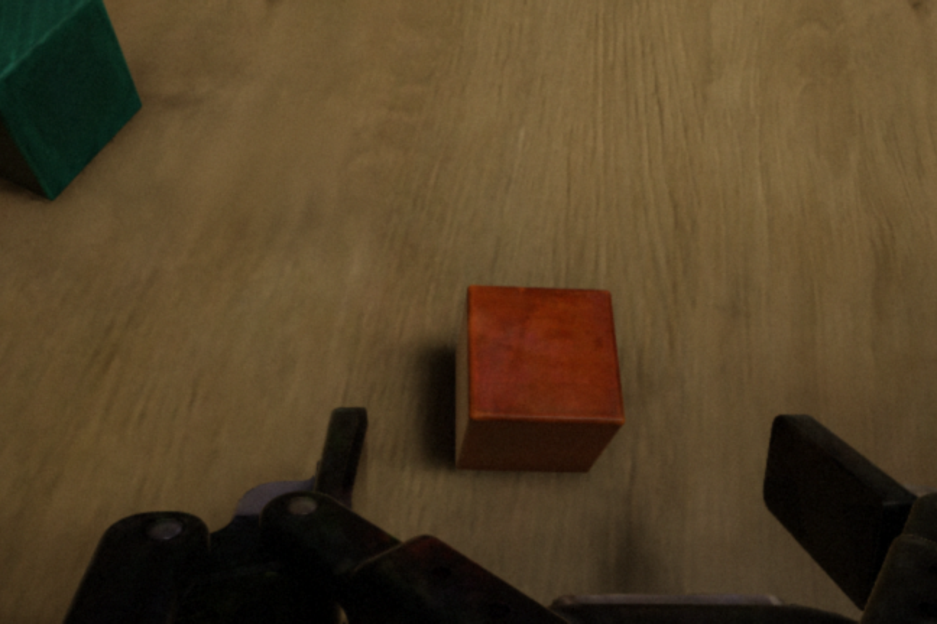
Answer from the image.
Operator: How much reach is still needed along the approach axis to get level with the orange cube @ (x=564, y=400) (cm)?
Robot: 1.5 centimeters.
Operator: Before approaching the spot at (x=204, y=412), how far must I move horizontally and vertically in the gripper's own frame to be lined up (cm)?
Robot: It's 9.4 centimeters left and 1.6 centimeters down in the gripper's frame.
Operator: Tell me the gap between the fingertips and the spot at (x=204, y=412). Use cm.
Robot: Close to 10.8 centimeters.
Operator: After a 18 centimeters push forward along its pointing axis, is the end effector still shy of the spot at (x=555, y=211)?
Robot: no
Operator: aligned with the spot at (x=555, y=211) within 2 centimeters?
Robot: no
